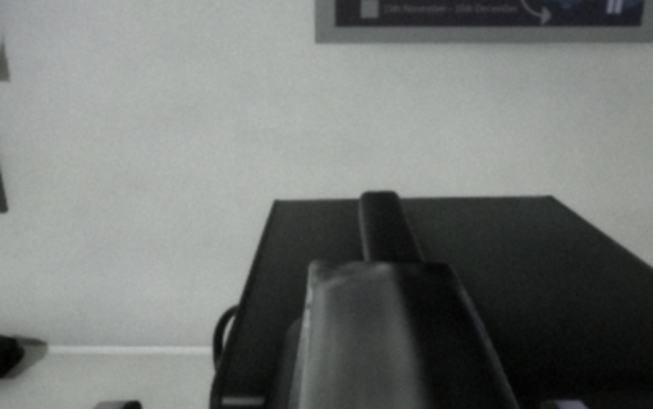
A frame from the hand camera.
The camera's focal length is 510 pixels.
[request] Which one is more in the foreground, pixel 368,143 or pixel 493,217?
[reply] pixel 493,217
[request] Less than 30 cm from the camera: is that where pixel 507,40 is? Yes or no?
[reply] No.
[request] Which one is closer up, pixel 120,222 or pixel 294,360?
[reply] pixel 294,360
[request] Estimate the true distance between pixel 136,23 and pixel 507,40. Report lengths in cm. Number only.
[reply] 34.6
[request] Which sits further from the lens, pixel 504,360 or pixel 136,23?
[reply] pixel 136,23
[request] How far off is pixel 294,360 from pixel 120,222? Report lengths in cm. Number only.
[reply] 44.5
